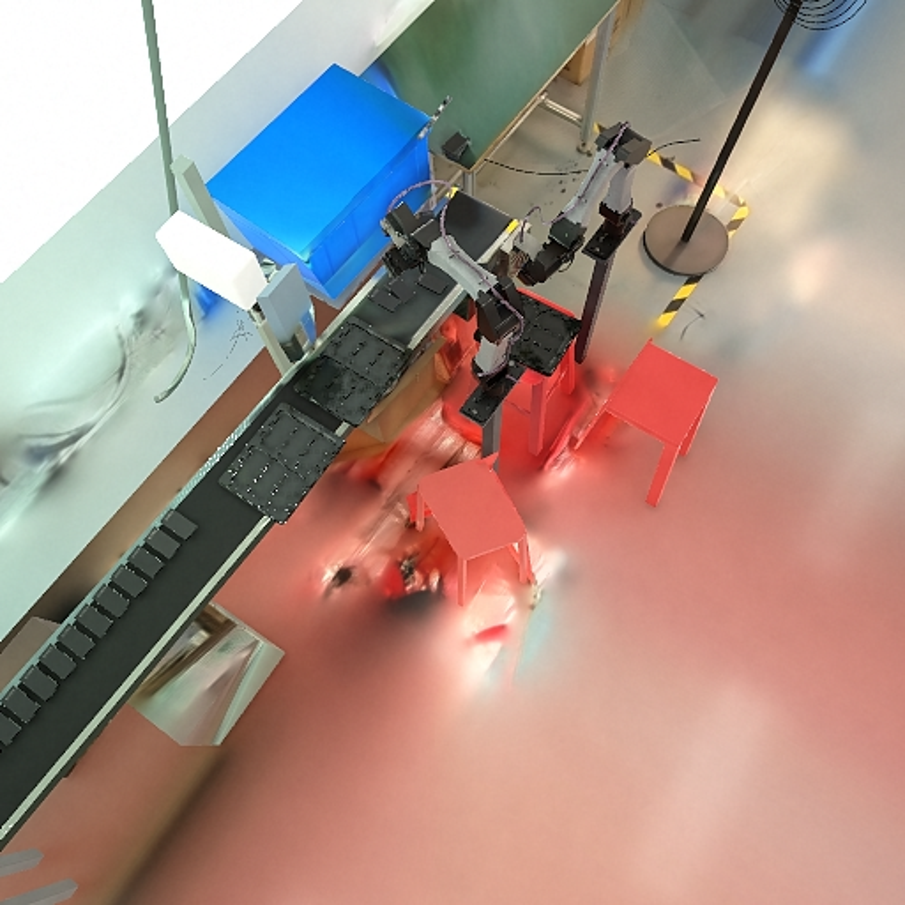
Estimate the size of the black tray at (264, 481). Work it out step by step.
Actual size ≈ 27.6 cm
Edge pixels: (249, 505), (313, 420)
Apparent size = sqrt((313 - 249)^2 + (505 - 420)^2) = 106 px
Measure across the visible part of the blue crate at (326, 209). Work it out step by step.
Actual size ≈ 62.1 cm
Edge pixels: (260, 250), (407, 104)
Apparent size = sqrt((407 - 260)^2 + (250 - 104)^2) = 207 px
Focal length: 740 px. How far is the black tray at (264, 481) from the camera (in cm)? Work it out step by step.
Distance from the camera = focal length * actual size / apparent size = 740 * 27.6 / 106 = 192.7 cm
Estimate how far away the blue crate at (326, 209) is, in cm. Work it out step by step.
Distance from the camera = focal length * actual size / apparent size = 740 * 62.1 / 207 = 222.0 cm
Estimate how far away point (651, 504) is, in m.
2.652
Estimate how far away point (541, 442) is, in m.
2.706
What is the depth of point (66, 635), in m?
1.800
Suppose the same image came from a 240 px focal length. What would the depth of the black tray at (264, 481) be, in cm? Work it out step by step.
Distance from the camera = focal length * actual size / apparent size = 240 * 27.6 / 106 = 62.5 cm
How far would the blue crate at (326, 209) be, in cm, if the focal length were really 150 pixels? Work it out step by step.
Distance from the camera = focal length * actual size / apparent size = 150 * 62.1 / 207 = 45.0 cm
